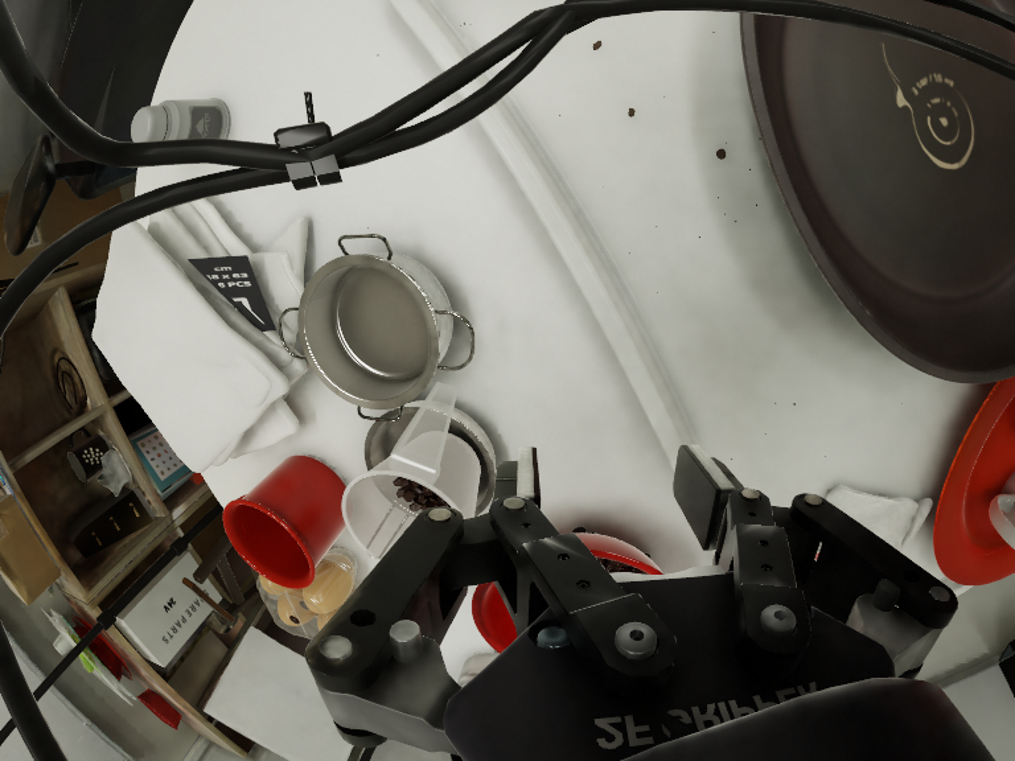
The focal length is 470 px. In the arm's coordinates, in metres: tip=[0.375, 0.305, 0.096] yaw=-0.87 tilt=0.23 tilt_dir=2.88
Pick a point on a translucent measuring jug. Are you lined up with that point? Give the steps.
Translucent measuring jug: pixel (442, 474)
Going straight down, the gripper lands at: (611, 350)
Offset right in the picture ≈ -0.092 m
Offset up in the picture ≈ -0.062 m
Picture right, in the arm's axes = (cos(yaw), sin(yaw)) = (cos(-0.87), sin(-0.87)) = (0.645, -0.764)
Picture up, in the arm's axes = (-sin(yaw), cos(yaw)) = (0.764, 0.645)
Move = offset right × picture right + offset up × picture up = -0.092 × (0.645, -0.764) + (-0.062) × (0.764, 0.645) = (-0.107, 0.030) m
Goal = tip + move = (0.375, 0.305) + (-0.107, 0.030) = (0.268, 0.335) m
Distance to move = √((-0.107)² + 0.030²) = 0.111 m
Lined up (within 0.02 m)? 0.111 ≥ 0.02, so no
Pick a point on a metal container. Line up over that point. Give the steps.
Metal container: pixel (354, 308)
Going straight down, the gripper lands at: (611, 350)
Offset right in the picture ≈ -0.165 m
Offset up in the picture ≈ 0.024 m
Picture right, in the arm's axes = (cos(yaw), sin(yaw)) = (cos(-0.87), sin(-0.87)) = (0.645, -0.764)
Picture up, in the arm's axes = (-sin(yaw), cos(yaw)) = (0.764, 0.645)
Move = offset right × picture right + offset up × picture up = -0.165 × (0.645, -0.764) + 0.024 × (0.764, 0.645) = (-0.088, 0.142) m
Goal = tip + move = (0.375, 0.305) + (-0.088, 0.142) = (0.287, 0.447) m
Distance to move = √((-0.088)² + 0.142²) = 0.167 m
Lined up already (within 0.02 m)? 0.167 ≥ 0.02, so no
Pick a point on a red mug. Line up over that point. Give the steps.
Red mug: pixel (291, 525)
Going straight down, the gripper lands at: (611, 350)
Offset right in the picture ≈ -0.211 m
Offset up in the picture ≈ -0.120 m
Picture right, in the arm's axes = (cos(yaw), sin(yaw)) = (cos(-0.87), sin(-0.87)) = (0.645, -0.764)
Picture up, in the arm's axes = (-sin(yaw), cos(yaw)) = (0.764, 0.645)
Move = offset right × picture right + offset up × picture up = -0.211 × (0.645, -0.764) + (-0.120) × (0.764, 0.645) = (-0.228, 0.084) m
Goal = tip + move = (0.375, 0.305) + (-0.228, 0.084) = (0.147, 0.389) m
Distance to move = √((-0.228)² + 0.084²) = 0.243 m
Lined up already (within 0.02 m)? 0.243 ≥ 0.02, so no
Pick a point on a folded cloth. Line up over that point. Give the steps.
Folded cloth: pixel (173, 342)
Going straight down, the gripper lands at: (611, 350)
Offset right in the picture ≈ -0.286 m
Offset up in the picture ≈ 0.016 m
Picture right, in the arm's axes = (cos(yaw), sin(yaw)) = (cos(-0.87), sin(-0.87)) = (0.645, -0.764)
Picture up, in the arm's axes = (-sin(yaw), cos(yaw)) = (0.764, 0.645)
Move = offset right × picture right + offset up × picture up = -0.286 × (0.645, -0.764) + 0.016 × (0.764, 0.645) = (-0.172, 0.229) m
Goal = tip + move = (0.375, 0.305) + (-0.172, 0.229) = (0.203, 0.534) m
Distance to move = √((-0.172)² + 0.229²) = 0.286 m
Lined up already (within 0.02 m)? 0.286 ≥ 0.02, so no
